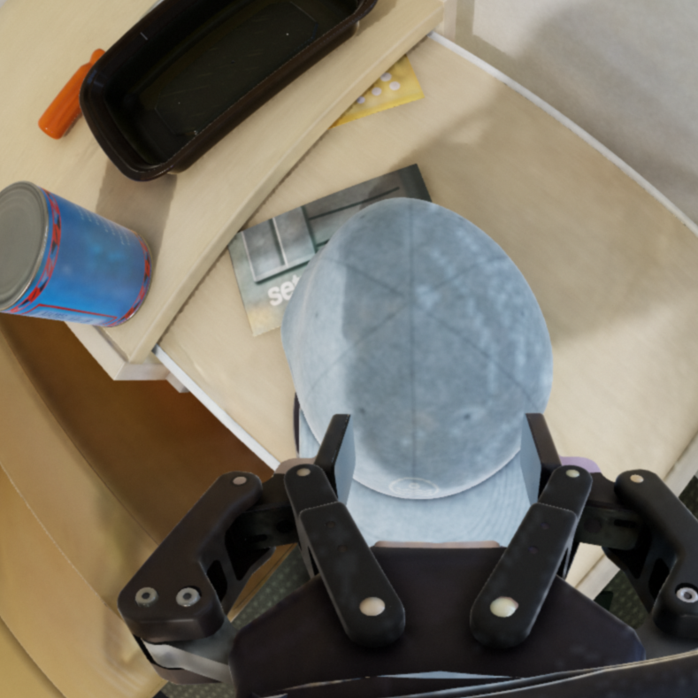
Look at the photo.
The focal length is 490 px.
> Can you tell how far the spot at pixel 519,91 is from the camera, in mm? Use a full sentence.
The spot at pixel 519,91 has a depth from the camera of 330 millimetres.
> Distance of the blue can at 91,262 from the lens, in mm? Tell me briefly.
The blue can at 91,262 sits 265 millimetres from the camera.
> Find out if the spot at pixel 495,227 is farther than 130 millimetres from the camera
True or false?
True.
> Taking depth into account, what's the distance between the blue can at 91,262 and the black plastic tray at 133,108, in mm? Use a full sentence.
Measured point to point, the blue can at 91,262 and the black plastic tray at 133,108 are 172 millimetres apart.
